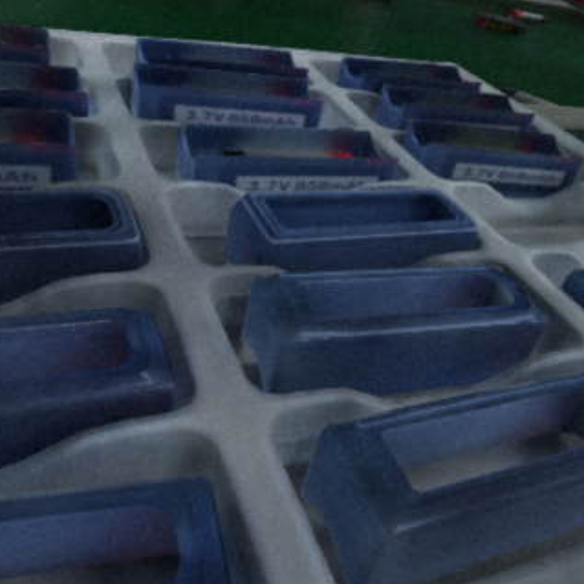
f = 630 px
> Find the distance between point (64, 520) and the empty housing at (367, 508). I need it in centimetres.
Around 5.1 centimetres
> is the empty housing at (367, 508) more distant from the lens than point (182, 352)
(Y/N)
N
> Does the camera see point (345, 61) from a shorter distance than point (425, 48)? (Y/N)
Y
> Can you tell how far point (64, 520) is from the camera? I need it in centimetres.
Around 10.6 centimetres
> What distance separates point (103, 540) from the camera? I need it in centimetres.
Around 11.2 centimetres
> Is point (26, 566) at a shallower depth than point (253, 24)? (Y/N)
Y
